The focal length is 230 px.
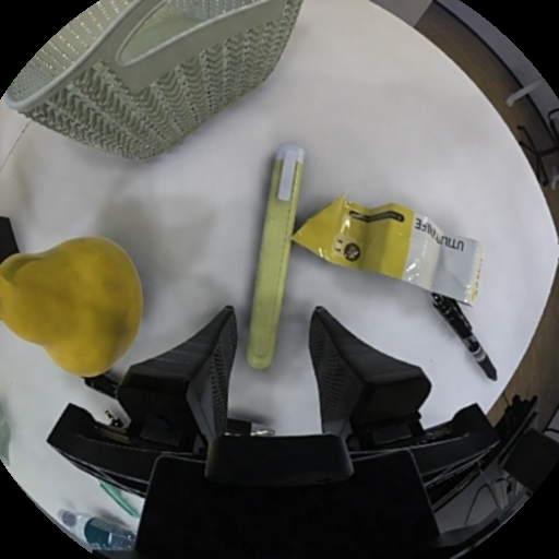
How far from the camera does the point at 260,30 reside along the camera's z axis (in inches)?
2.19

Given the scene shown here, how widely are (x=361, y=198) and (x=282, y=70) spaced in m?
0.114

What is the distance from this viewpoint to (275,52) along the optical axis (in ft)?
0.267

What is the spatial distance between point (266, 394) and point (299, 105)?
0.187 metres

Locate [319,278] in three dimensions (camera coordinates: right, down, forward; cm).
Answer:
(2.2, 0.0, 12.7)

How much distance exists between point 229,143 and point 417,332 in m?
0.171

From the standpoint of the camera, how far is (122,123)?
6.2cm

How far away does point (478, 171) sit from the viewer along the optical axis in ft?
0.432

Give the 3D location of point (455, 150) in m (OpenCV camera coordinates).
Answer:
(0.147, -0.108, 0.129)

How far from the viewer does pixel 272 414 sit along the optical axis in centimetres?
12.9

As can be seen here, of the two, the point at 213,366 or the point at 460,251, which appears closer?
the point at 213,366

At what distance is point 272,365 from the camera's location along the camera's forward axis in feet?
0.418

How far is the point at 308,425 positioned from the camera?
131mm

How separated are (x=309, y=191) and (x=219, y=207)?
0.052 m

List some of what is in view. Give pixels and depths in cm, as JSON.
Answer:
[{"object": "yellow knife", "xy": [263, 290], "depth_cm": 11.6}, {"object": "folded packaging", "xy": [384, 230], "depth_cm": 10.7}, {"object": "yellow pear", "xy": [92, 328], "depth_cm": 7.0}, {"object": "black pen", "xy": [465, 332], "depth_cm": 12.4}]

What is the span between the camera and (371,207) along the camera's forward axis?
0.415 feet

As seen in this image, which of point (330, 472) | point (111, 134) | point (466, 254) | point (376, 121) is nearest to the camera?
point (330, 472)

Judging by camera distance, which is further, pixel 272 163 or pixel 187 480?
pixel 272 163
